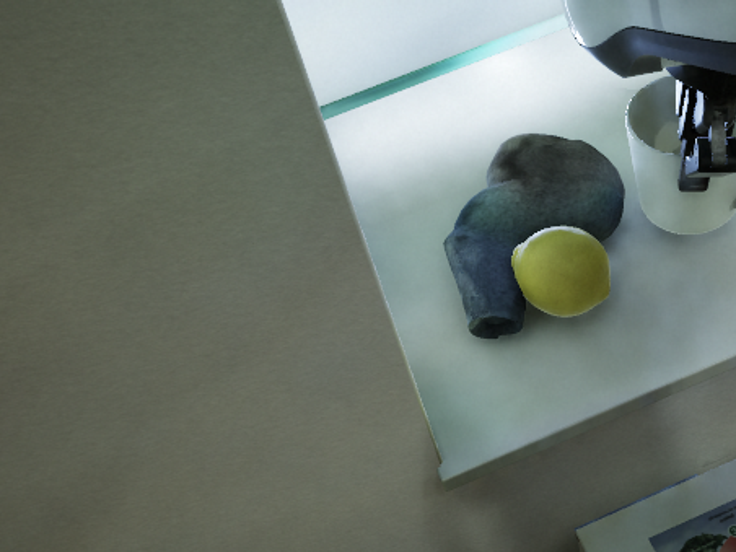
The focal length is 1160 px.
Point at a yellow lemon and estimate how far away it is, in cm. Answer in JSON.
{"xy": [565, 258], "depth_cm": 85.1}
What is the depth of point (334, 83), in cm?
100.8
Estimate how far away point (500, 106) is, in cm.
106.6
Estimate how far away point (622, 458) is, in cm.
92.0
